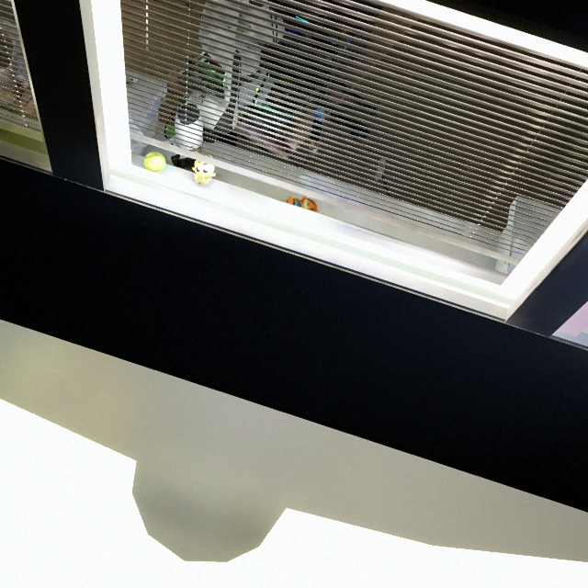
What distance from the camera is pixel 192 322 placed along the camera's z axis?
253.2 cm

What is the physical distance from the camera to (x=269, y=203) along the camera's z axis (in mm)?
2061

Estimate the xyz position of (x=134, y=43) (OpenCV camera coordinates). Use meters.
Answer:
(-0.941, -1.479, 3.968)

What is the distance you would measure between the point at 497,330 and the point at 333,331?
0.552m

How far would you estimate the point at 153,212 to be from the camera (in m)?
2.012

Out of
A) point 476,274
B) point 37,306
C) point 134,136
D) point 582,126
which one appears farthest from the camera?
point 37,306

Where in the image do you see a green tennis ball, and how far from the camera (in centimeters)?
[154,164], 200.1 centimeters

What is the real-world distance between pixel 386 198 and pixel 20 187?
1275 mm

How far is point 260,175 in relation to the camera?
1911 millimetres

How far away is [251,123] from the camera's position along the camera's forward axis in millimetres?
2650

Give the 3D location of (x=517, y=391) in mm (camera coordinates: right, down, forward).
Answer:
(764, 334, 2294)

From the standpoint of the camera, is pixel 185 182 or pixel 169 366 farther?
pixel 169 366

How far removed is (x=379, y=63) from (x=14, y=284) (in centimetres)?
182.0

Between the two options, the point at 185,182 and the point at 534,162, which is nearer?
the point at 534,162

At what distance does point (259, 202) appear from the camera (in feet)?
6.747

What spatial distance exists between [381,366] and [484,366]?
1.209ft

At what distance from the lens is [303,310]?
223.7 cm

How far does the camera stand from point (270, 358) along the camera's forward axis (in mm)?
2600
